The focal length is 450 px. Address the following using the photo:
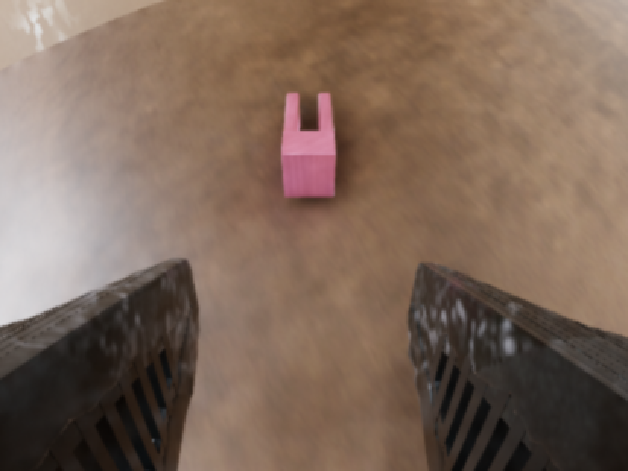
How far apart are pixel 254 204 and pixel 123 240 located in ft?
0.141

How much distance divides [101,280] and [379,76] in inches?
4.96

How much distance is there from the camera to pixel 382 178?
0.467 feet

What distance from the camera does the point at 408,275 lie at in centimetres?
12.5

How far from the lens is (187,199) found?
0.454 ft

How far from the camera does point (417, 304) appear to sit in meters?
0.070

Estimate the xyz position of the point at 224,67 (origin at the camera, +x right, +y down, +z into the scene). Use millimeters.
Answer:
(-36, -69, 172)

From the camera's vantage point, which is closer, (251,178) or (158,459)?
(158,459)

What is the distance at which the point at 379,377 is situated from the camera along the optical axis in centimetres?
11.0

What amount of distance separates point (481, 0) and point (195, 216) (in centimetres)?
18.7

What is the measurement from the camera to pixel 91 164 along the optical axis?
0.147 metres

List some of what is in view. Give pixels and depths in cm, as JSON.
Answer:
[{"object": "pink pronged block", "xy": [298, 164], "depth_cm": 12.5}]

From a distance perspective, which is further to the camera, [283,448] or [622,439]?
[283,448]

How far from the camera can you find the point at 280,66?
17.2cm

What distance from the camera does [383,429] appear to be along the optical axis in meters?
0.103

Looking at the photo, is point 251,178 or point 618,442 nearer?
point 618,442

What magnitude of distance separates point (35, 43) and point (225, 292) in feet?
0.576

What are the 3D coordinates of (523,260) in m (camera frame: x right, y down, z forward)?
(0.064, 0.007, 0.127)
